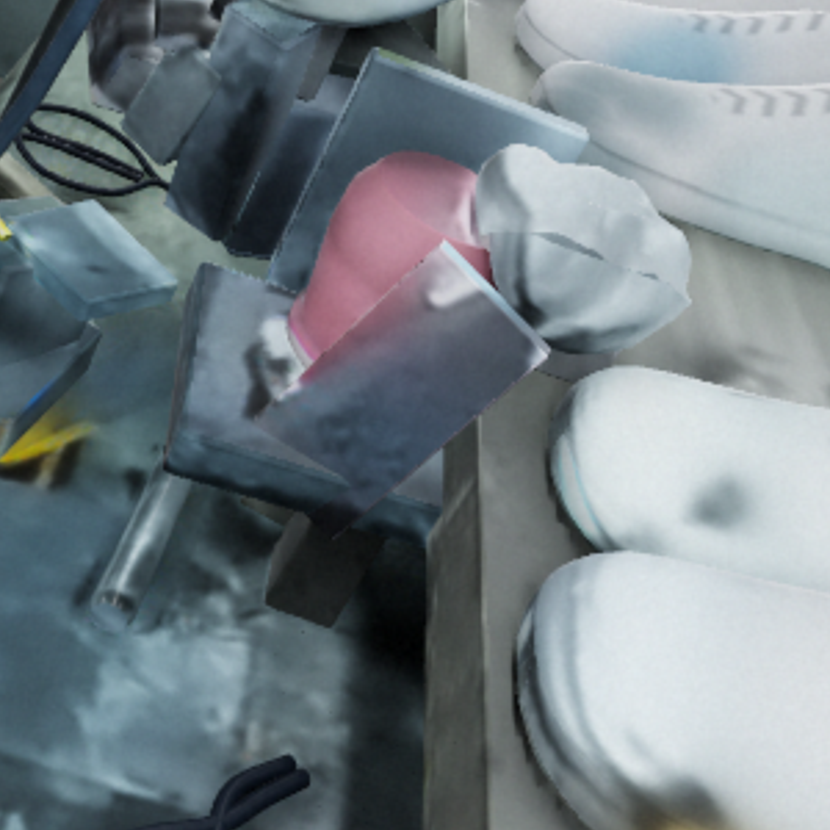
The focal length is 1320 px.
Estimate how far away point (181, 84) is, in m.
0.490
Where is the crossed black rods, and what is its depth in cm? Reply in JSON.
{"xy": [228, 820], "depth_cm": 52.1}
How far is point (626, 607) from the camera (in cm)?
35.4
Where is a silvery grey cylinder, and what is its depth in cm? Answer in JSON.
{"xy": [120, 582], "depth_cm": 57.5}
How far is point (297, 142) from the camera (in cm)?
51.3
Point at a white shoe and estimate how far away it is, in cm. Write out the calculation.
Location: (792, 167)
Edge pixels: (757, 248), (814, 86)
Apparent size = sqrt((814 - 757)^2 + (248 - 86)^2) = 172 px
Real size ≈ 9.1 cm
Distance = focal length * real size / apparent size = 1320 * 9.1 / 172 = 69.8 cm
